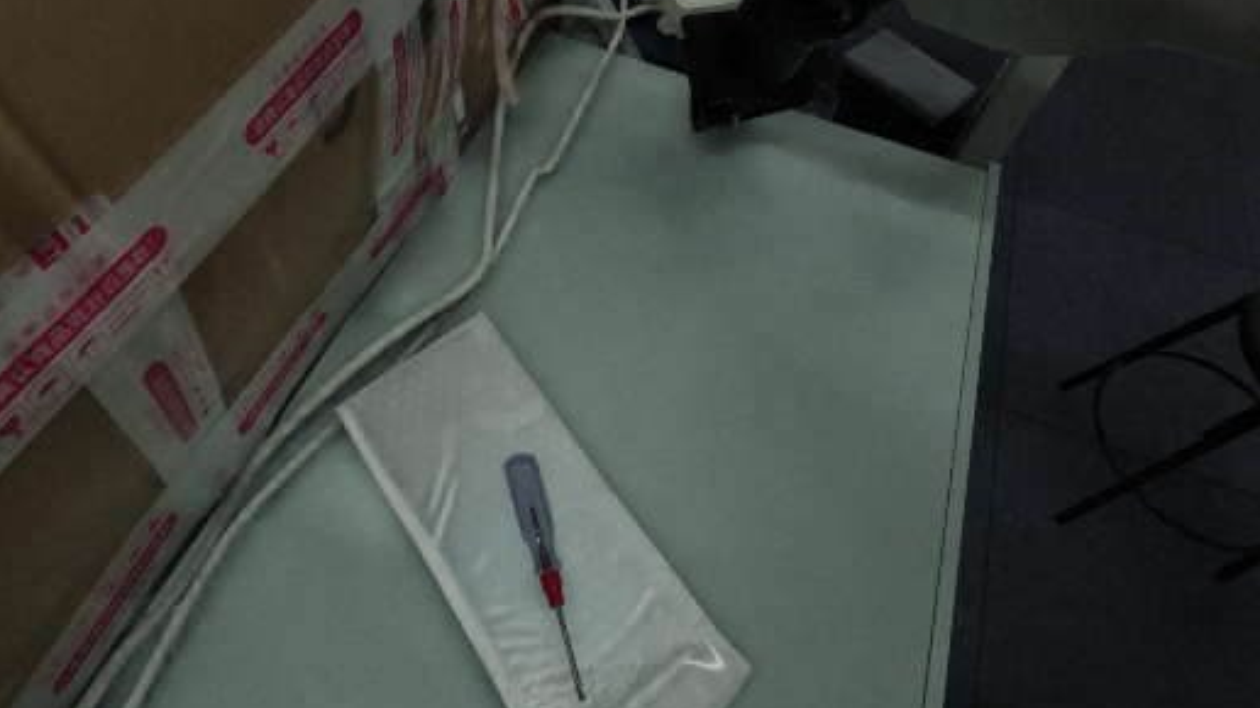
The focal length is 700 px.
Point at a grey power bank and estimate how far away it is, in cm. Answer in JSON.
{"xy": [914, 74], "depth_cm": 64.0}
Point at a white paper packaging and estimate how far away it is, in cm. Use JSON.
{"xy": [643, 675], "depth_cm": 36.5}
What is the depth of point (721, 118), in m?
0.513
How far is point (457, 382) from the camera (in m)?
0.431
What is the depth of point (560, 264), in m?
0.502
